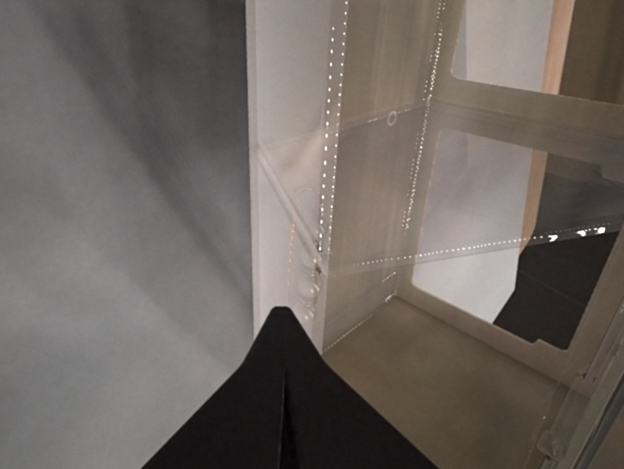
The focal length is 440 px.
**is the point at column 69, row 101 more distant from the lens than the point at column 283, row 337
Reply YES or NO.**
YES

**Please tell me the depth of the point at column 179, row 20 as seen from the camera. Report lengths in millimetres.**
The camera is 124 mm from the point at column 179, row 20.

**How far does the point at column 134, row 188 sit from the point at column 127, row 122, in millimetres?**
About 20 mm.

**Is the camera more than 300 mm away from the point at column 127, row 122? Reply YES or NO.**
NO

